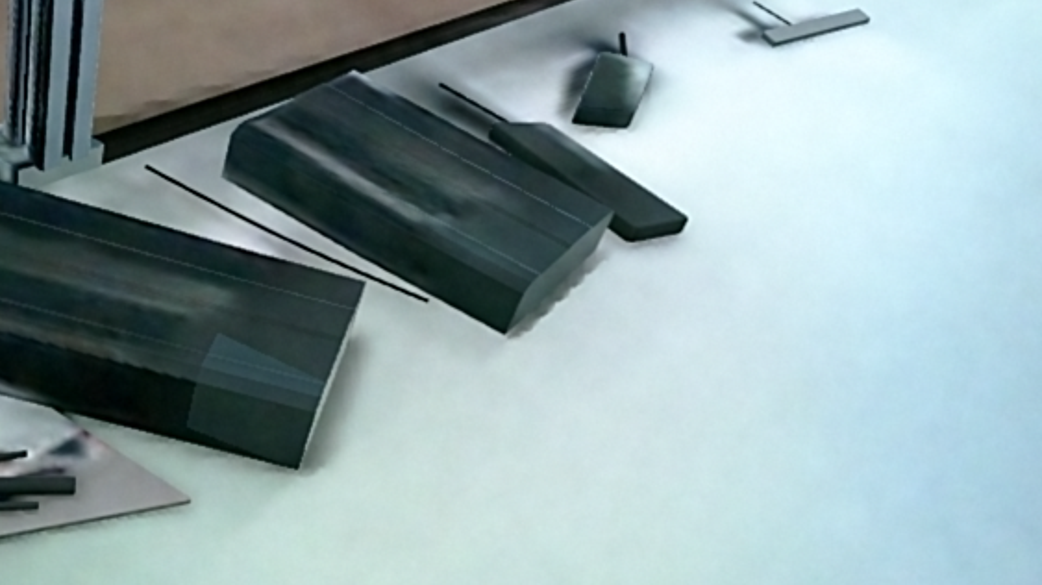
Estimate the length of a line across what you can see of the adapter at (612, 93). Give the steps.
Actual size ≈ 5.1 cm
Endpoints: (586, 83), (638, 103)
Apparent size = √((638 - 586)² + (103 - 83)²) = 56 px
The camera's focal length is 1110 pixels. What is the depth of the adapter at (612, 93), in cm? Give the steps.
Distance = focal length × actual size / apparent size = 1110 × 5.1 / 56 = 101.1 cm
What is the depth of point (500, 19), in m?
1.131
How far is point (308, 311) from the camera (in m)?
0.627
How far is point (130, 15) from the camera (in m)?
0.943
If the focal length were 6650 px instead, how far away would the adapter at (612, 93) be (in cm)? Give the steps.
Distance = focal length × actual size / apparent size = 6650 × 5.1 / 56 = 605.6 cm
